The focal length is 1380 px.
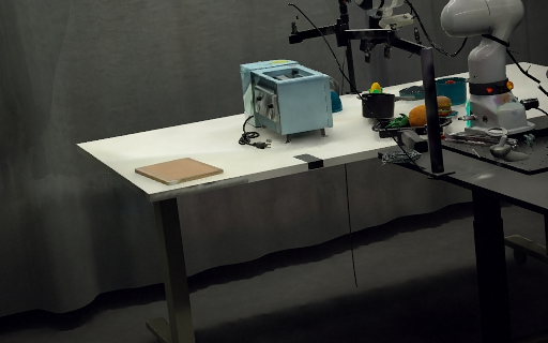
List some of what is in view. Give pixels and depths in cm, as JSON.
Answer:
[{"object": "brown cutting board", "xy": [189, 166], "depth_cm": 428.8}, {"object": "light blue toaster oven", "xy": [274, 84], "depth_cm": 448.1}]

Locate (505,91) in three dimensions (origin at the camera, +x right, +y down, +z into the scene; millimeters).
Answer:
(686, -236, 4069)

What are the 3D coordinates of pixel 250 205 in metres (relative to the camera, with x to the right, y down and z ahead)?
(-0.094, 0.138, 5.614)

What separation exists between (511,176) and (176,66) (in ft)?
6.52

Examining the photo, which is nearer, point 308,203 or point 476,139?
point 476,139

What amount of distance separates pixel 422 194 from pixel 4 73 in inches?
76.19

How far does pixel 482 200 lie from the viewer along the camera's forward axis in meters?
4.26

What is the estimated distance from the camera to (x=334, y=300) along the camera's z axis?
207.59 inches

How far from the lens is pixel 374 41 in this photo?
15.821 ft

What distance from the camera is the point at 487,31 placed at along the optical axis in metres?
4.06

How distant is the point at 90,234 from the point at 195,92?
69.5 cm

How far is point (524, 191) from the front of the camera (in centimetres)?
360.0

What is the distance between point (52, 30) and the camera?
5.18 metres

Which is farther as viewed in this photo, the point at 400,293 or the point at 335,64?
the point at 335,64

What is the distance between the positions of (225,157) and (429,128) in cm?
83.0

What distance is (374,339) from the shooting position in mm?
4829

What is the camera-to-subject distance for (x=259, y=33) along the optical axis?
5.55 meters
